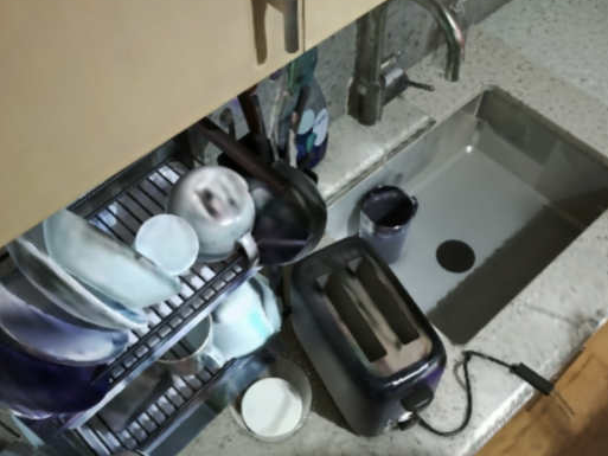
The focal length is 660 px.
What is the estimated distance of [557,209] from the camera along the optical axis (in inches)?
59.35

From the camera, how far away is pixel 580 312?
1126mm

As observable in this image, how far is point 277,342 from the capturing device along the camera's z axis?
42.87 inches

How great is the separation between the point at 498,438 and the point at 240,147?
1.415m

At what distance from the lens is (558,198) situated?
149.0 cm

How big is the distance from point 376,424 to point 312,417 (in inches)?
4.86

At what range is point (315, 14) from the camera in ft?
1.985

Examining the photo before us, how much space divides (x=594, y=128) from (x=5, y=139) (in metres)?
1.216

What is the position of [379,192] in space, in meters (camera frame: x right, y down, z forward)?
(0.158, -0.074, 1.375)

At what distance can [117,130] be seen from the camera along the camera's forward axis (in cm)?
52.0

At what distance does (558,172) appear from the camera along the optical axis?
1.444 meters

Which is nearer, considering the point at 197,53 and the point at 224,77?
the point at 197,53

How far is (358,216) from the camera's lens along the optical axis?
1413mm

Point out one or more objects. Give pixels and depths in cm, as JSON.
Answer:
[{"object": "clear tub", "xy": [275, 406], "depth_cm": 101.7}, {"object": "mug", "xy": [395, 217], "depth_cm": 143.3}, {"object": "small pan", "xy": [302, 211], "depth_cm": 78.6}, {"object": "toaster", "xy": [357, 327], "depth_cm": 95.9}]

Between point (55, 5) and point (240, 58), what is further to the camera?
point (240, 58)

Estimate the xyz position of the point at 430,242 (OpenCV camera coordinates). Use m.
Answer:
(0.281, 0.032, 1.466)

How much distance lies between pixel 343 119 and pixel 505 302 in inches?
20.11

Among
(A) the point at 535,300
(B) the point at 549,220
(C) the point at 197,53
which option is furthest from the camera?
(B) the point at 549,220
